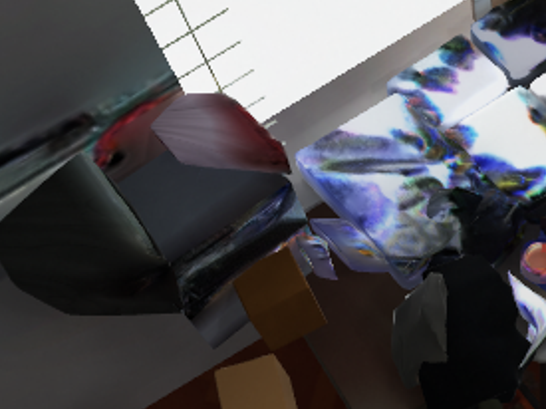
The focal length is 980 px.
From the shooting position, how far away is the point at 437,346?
6.632ft

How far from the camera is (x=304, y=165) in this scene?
2.331 meters

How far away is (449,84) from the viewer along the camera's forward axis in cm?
238.6

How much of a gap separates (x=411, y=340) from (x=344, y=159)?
47.9 centimetres

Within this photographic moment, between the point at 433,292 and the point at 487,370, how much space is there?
0.618ft

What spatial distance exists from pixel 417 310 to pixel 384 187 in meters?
0.313

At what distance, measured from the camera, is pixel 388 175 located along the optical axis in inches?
88.58

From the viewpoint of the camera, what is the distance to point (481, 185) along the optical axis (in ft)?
7.335

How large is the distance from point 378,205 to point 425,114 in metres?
0.293

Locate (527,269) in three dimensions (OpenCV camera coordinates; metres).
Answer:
(0.549, 0.139, 2.148)

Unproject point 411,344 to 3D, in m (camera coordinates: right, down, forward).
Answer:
(0.294, 0.294, 2.077)

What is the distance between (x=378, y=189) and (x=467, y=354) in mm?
428

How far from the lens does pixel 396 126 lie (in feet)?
7.711

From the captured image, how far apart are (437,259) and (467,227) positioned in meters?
0.095

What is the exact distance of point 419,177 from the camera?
7.356 ft

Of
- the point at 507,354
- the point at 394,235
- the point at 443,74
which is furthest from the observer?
the point at 443,74

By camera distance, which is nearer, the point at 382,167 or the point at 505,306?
the point at 505,306

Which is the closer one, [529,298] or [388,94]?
[529,298]

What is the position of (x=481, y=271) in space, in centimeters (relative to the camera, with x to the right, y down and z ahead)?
(43.9, 14.0, 209.0)

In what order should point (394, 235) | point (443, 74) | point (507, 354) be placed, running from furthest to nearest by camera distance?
point (443, 74) > point (394, 235) > point (507, 354)

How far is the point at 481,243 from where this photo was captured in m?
2.176

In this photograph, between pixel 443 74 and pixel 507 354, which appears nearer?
pixel 507 354

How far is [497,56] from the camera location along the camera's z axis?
237.4 centimetres
